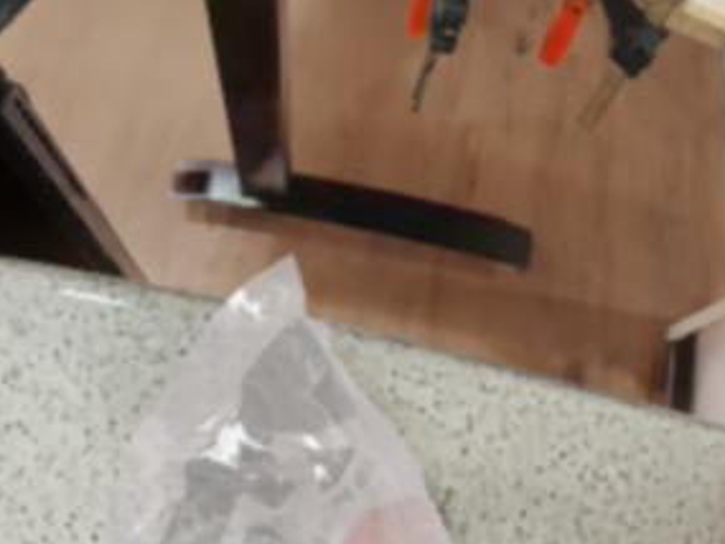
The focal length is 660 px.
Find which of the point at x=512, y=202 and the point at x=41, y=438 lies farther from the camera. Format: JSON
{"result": "point at x=512, y=202"}

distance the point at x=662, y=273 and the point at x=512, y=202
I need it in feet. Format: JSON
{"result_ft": 1}

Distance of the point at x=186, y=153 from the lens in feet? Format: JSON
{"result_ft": 4}

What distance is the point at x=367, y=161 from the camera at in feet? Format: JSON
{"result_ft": 4}

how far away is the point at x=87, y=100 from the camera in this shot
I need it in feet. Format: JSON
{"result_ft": 4}

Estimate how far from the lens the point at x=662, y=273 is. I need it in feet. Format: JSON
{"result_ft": 4}

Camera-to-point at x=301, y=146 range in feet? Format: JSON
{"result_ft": 4}

